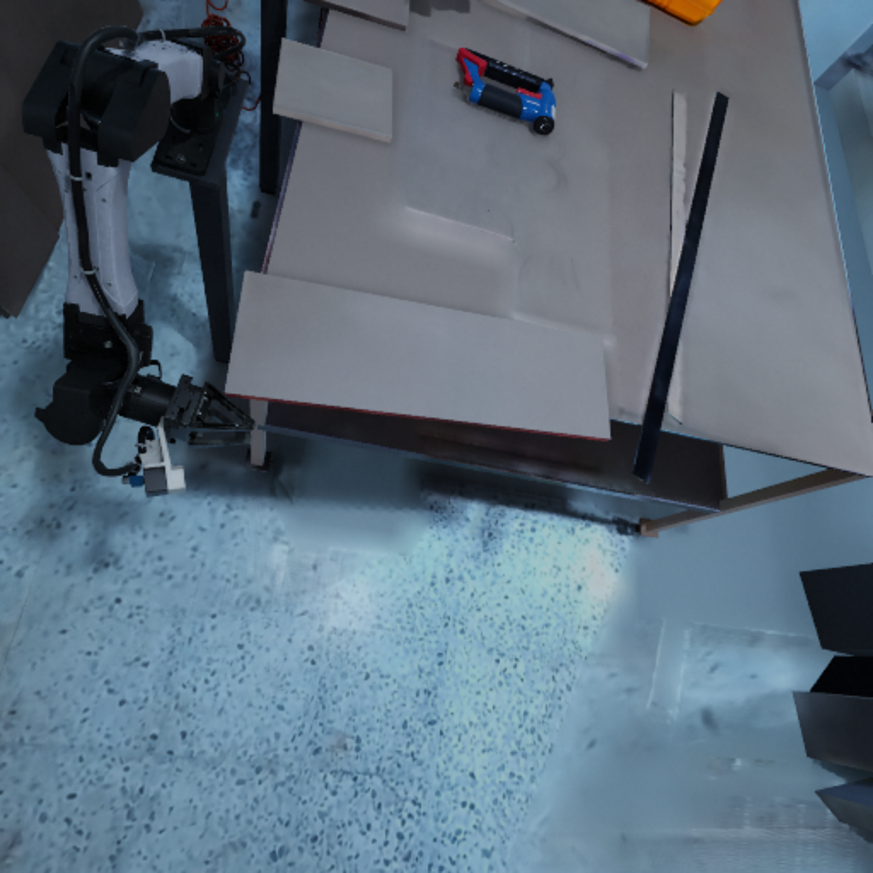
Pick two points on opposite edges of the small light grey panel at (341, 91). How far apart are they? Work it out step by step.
True size ≈ 20.3 cm
Edges: (276, 75), (391, 104)
Apparent size = √((391 - 276)² + (104 - 75)²) = 119 px
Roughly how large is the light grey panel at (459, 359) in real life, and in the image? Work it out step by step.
True size ≈ 60.4 cm
Edges: (233, 333), (604, 377)
Apparent size = √((604 - 233)² + (377 - 333)²) = 374 px
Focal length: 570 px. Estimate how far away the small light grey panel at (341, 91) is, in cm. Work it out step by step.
Distance = focal length · true size / apparent size = 570 · 20.3 / 119 = 97.2 cm
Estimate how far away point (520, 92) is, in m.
1.122
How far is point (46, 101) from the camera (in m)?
0.505
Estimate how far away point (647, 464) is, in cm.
95.3
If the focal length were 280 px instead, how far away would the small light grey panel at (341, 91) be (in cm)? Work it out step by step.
Distance = focal length · true size / apparent size = 280 · 20.3 / 119 = 47.8 cm
